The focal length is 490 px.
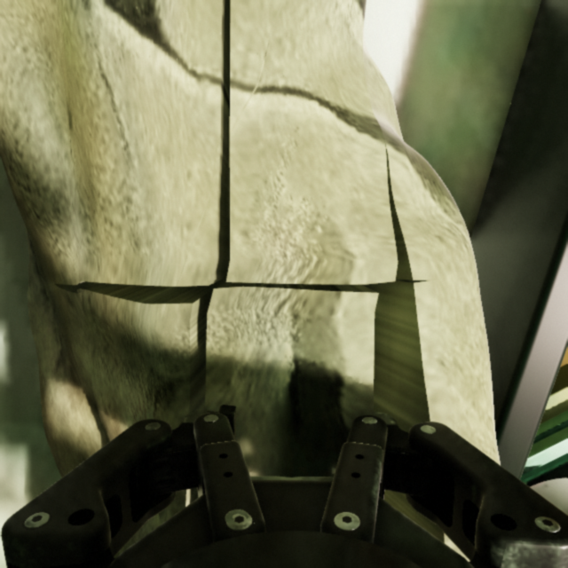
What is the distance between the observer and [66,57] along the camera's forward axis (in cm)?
17.4

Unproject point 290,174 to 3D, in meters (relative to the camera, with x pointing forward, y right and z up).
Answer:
(0.182, 0.002, 0.040)

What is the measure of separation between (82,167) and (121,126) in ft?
0.076

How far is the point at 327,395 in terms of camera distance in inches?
6.76

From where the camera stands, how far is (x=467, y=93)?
262 mm

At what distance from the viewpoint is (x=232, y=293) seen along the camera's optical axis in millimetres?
180

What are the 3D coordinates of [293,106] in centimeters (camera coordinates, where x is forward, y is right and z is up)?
(18.4, 0.3, 6.6)

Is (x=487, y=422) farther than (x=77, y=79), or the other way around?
(x=487, y=422)

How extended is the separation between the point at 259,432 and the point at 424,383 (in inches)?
2.46

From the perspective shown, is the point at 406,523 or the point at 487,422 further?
the point at 487,422

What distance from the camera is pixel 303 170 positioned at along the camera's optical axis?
0.183 metres

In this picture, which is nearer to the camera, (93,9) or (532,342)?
(93,9)

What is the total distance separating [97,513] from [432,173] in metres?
0.179

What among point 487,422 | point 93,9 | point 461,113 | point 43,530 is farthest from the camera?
point 461,113

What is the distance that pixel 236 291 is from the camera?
180 mm

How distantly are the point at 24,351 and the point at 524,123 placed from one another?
299 millimetres

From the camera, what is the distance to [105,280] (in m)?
0.184

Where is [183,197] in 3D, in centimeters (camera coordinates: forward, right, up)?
(17.4, -3.5, 3.0)

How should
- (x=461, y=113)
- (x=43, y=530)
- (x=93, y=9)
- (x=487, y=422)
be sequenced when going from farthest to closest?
1. (x=461, y=113)
2. (x=487, y=422)
3. (x=93, y=9)
4. (x=43, y=530)

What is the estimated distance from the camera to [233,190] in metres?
0.178

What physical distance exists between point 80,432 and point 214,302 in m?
0.106

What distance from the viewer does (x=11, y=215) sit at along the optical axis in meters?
0.273

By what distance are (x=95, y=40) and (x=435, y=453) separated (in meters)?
0.173
